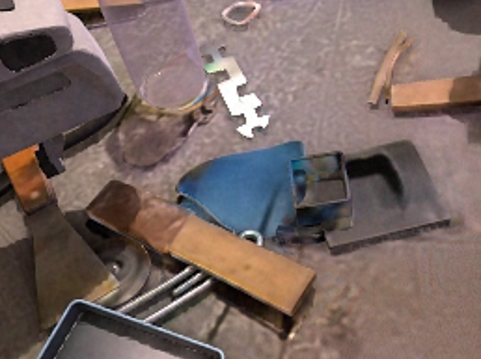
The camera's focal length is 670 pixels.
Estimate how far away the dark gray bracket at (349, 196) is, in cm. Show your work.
Real size ≈ 11.2 cm
Opposite edges: (293, 206), (434, 183)
Size in the image = √((434 - 293)² + (206 - 183)²) = 143 px
Distance from the camera = focal length · real size / size in the image = 670 · 11.2 / 143 = 52.5 cm
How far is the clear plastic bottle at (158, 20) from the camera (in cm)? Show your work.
Real size ≈ 6.2 cm
Opposite edges: (112, 34), (188, 12)
Size in the image = √((188 - 112)² + (34 - 12)²) = 79 px
Distance from the camera = focal length · real size / size in the image = 670 · 6.2 / 79 = 52.6 cm
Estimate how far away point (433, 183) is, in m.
0.53
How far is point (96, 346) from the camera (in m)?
0.46
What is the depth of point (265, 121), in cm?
58.1
